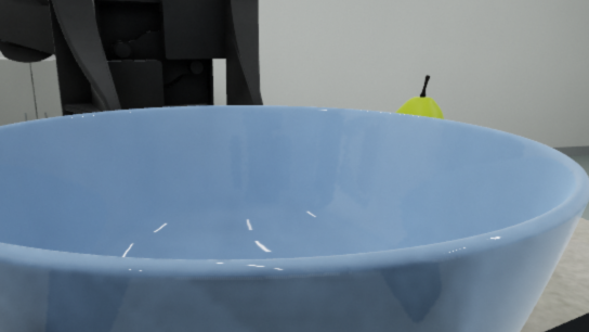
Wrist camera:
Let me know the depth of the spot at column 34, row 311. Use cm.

Estimated at 7.3cm.

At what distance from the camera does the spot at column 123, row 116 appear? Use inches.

8.9in, roughly.

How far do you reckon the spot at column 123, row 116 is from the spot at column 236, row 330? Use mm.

Looks like 180mm.

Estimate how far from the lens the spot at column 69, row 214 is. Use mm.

I'd estimate 198mm.

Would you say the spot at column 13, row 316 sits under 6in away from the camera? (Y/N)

Y

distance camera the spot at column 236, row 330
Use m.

Its depth is about 0.070m.

